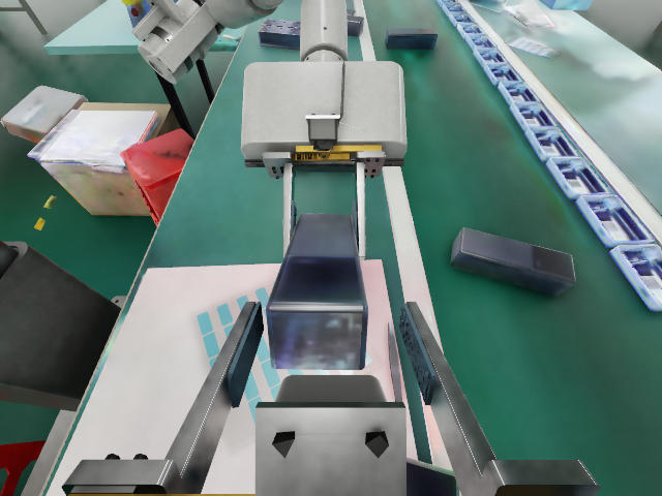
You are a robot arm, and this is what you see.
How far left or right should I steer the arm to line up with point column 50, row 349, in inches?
13.7 inches left

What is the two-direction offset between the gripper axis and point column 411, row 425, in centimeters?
9.3 centimeters right, 21.8 centimeters down

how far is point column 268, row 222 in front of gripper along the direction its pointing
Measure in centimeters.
~35.0 centimeters

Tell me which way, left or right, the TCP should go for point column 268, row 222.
Left

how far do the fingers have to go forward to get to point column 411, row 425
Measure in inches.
~3.3 inches

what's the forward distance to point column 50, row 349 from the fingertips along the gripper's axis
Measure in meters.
~0.136 meters

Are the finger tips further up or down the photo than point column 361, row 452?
Up

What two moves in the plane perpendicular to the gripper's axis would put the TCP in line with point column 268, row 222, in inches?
4.4 inches left, 2.3 inches down

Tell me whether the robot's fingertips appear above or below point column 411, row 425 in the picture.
Above

